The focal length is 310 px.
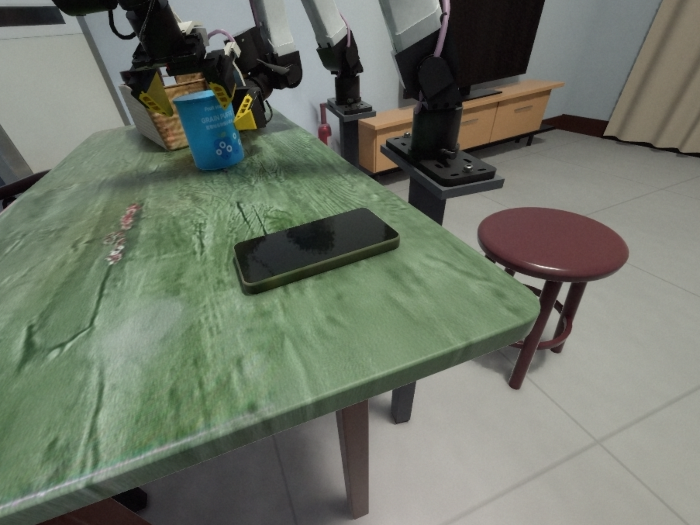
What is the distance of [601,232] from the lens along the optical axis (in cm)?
88.5

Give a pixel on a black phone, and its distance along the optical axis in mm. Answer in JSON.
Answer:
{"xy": [302, 247], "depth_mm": 306}

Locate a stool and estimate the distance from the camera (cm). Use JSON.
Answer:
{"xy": [499, 236], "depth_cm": 88.7}

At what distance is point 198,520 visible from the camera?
70.5 cm

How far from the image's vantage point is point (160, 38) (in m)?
0.382

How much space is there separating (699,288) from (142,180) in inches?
74.47

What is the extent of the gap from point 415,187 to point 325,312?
1.038ft

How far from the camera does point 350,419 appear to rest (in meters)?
0.440

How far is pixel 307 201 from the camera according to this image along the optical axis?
42.3cm

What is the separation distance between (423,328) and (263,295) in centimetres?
13.8

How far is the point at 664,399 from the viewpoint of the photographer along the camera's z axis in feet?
3.289

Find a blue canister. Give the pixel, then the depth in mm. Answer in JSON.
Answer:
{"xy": [218, 133], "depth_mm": 520}

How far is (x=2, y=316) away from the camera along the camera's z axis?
252mm

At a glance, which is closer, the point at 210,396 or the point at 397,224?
the point at 210,396

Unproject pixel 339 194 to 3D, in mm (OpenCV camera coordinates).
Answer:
(-23, -94, 436)

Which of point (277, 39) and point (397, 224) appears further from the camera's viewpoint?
point (277, 39)

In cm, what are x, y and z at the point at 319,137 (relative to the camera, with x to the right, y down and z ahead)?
(-22.9, -77.0, 194.0)

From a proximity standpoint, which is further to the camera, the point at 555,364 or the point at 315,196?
the point at 555,364

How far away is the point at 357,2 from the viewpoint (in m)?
1.788

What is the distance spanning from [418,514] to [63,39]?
1919mm
